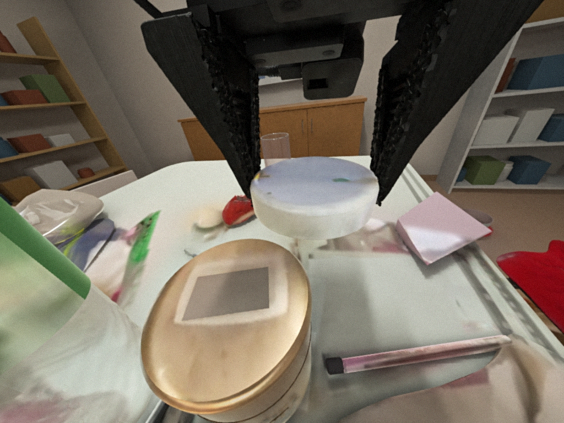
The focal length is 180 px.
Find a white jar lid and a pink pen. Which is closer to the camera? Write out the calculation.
White jar lid: at (304, 186), depth ≈ 8.9 cm
Pink pen: at (457, 346), depth ≈ 13.5 cm
Depths: 8.9 < 13.5
Closer: white jar lid
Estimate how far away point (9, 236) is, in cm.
7.3
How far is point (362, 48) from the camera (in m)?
0.12
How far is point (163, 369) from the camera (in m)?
0.07
